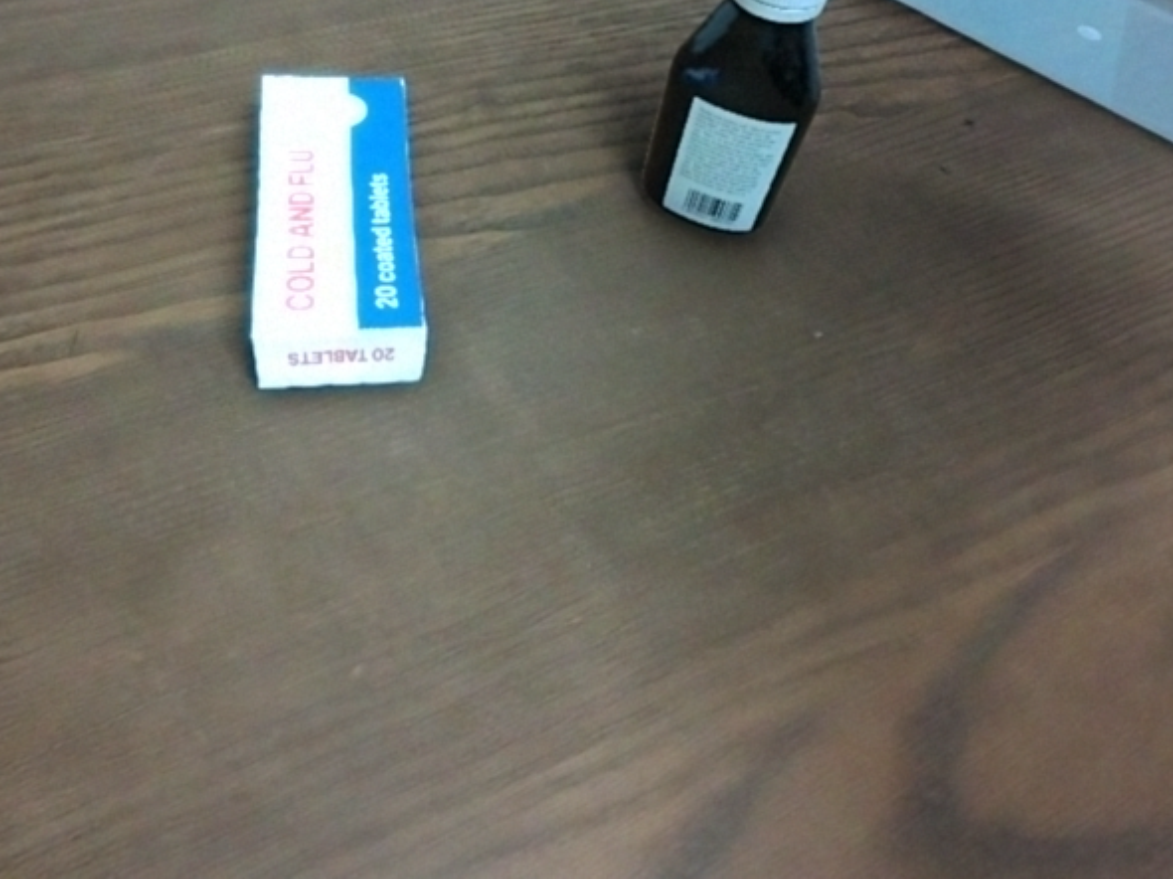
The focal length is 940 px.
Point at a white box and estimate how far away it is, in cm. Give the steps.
Pixel: (336, 217)
Opposite edges: (258, 231), (413, 231)
Apparent size = 413 - 258 = 155 px
Real size ~ 4.8 cm
Distance = focal length * real size / apparent size = 940 * 4.8 / 155 = 29.1 cm
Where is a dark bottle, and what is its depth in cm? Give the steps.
Pixel: (748, 108)
Opposite edges: (664, 87), (808, 128)
Apparent size = sqrt((808 - 664)**2 + (128 - 87)**2) = 150 px
Real size ~ 5.0 cm
Distance = focal length * real size / apparent size = 940 * 5.0 / 150 = 31.3 cm
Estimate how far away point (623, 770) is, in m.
0.233
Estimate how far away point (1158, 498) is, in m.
0.301
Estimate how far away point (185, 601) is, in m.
0.248
